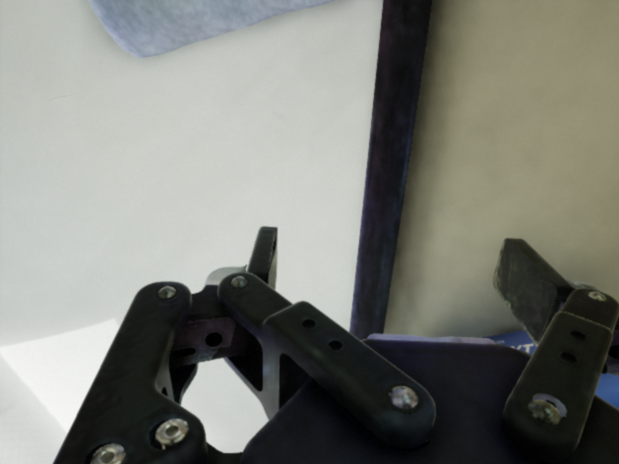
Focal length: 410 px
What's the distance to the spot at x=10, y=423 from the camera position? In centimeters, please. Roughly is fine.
36
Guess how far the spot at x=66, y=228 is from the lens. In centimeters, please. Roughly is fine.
25
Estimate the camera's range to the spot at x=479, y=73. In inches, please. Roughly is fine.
7
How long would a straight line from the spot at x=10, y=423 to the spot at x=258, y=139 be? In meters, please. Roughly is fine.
0.35
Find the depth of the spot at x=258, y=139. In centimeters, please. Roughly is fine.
20
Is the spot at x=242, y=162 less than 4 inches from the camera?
nope
